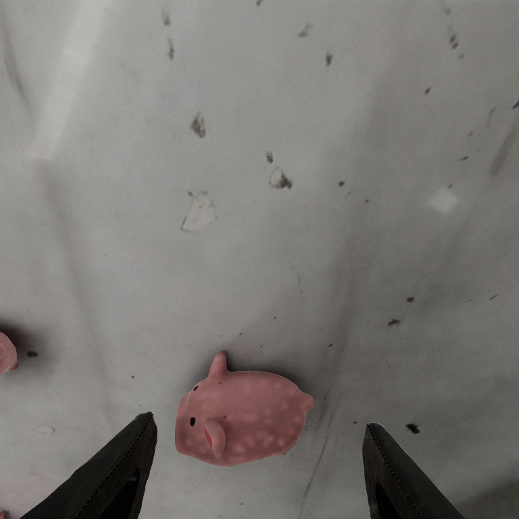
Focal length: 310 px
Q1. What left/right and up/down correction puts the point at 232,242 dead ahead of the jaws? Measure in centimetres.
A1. 0.9 left / 5.5 up

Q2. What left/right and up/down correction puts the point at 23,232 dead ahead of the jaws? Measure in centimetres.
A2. 7.1 left / 5.7 up

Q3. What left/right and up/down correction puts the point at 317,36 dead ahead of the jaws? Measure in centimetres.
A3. 1.2 right / 10.4 up

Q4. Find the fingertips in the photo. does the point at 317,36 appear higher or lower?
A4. higher

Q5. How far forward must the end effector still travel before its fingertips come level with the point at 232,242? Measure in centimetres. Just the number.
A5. 1.9

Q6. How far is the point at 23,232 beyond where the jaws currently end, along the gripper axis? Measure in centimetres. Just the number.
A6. 1.9

